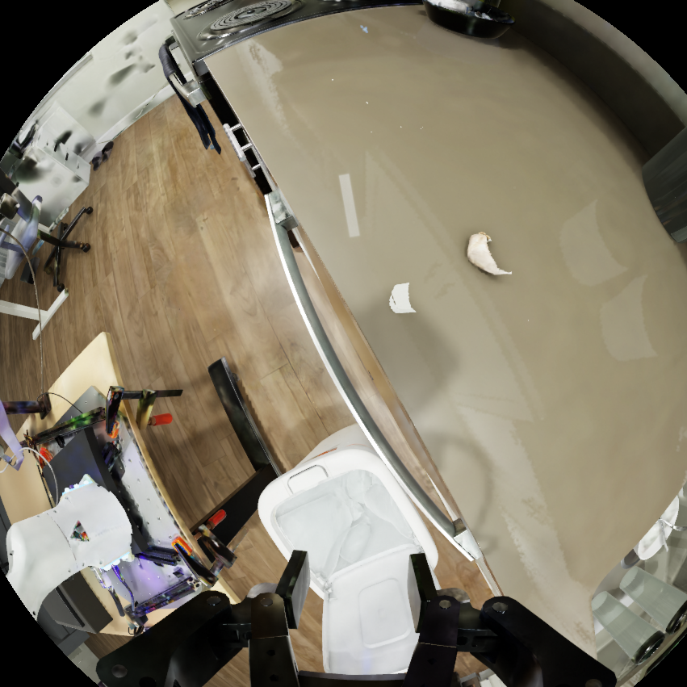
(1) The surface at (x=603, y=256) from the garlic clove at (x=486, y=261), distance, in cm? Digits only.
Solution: 16.1
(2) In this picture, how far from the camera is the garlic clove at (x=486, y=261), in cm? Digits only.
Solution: 19.9
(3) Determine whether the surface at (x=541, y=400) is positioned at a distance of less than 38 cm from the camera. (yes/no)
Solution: yes
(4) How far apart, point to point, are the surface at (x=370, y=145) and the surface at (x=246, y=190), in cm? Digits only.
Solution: 130.0
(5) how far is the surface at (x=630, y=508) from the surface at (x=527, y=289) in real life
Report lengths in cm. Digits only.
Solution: 28.7
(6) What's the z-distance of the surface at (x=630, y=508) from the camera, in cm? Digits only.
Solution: 16.6
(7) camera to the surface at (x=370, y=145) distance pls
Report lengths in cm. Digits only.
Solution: 23.6
